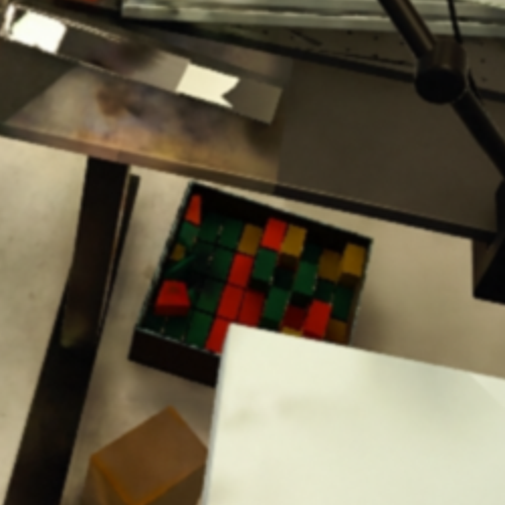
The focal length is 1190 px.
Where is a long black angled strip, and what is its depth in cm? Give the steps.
Pixel: (49, 31)
Edge pixels: (6, 15), (276, 102)
Size in the image = sqrt((276 - 6)**2 + (102 - 15)**2) = 284 px
Physical size ~ 24.5 cm
Distance from the camera = focal length * physical size / size in the image = 1190 * 24.5 / 284 = 102.7 cm
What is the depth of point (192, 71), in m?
1.018
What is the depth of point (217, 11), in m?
1.056
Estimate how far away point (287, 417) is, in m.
0.698
